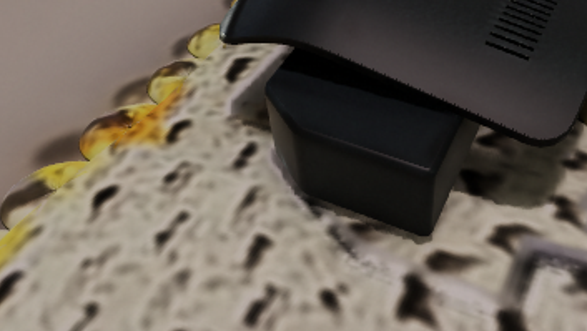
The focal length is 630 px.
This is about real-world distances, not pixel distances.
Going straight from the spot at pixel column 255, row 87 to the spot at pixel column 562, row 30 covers 0.09 meters.
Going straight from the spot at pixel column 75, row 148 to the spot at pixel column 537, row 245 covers 0.12 meters.
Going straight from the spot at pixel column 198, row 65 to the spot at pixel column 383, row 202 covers 0.09 meters.
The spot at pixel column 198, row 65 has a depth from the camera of 0.20 meters.
